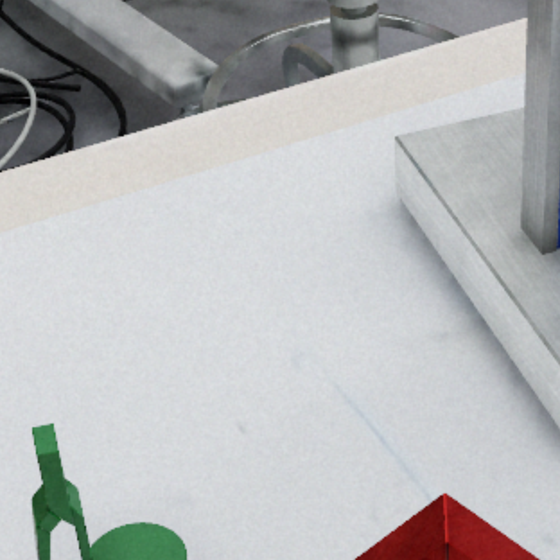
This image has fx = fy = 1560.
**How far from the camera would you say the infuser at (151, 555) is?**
377 millimetres, roughly.

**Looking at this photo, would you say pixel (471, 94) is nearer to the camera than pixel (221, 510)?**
No

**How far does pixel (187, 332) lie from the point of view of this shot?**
Close to 494 millimetres.

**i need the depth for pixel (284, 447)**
Its depth is about 448 millimetres.

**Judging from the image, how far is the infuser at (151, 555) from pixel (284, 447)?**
approx 79 millimetres

